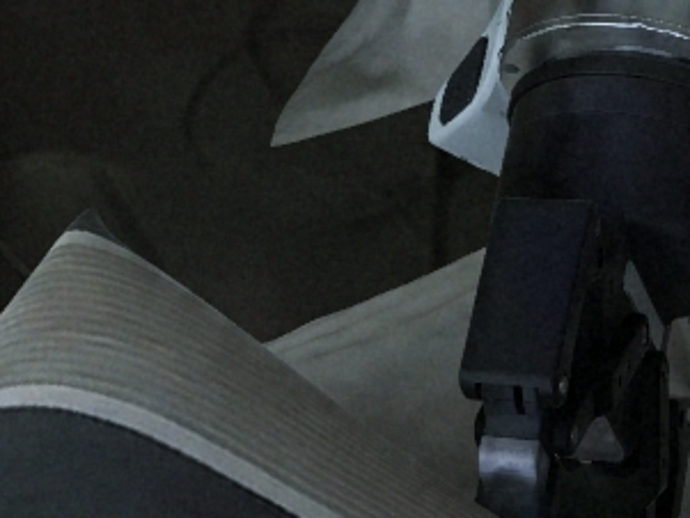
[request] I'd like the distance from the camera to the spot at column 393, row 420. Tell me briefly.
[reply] The camera is 108.8 centimetres from the spot at column 393, row 420.
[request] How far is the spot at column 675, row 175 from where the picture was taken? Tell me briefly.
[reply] Its depth is about 94.5 centimetres.
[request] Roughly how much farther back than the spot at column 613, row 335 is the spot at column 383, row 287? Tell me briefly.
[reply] The spot at column 383, row 287 is farther by 92.2 centimetres.
